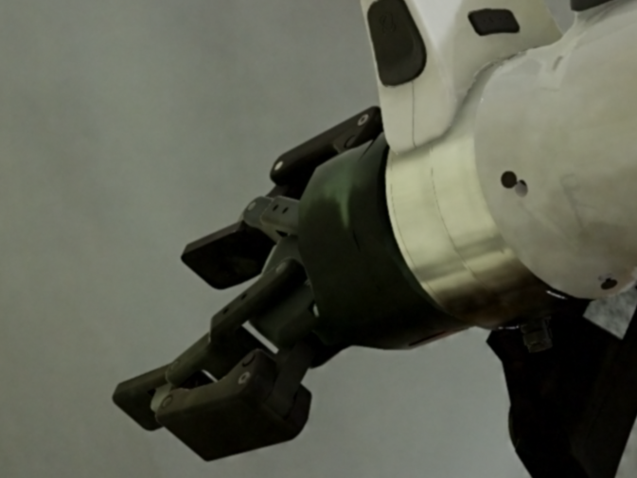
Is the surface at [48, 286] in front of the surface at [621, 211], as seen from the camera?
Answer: no
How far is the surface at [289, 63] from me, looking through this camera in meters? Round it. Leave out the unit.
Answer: 2.1
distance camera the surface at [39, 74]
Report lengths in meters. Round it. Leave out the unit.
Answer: 2.1
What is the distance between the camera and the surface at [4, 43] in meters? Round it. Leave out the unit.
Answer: 2.1
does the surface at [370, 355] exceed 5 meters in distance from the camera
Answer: no
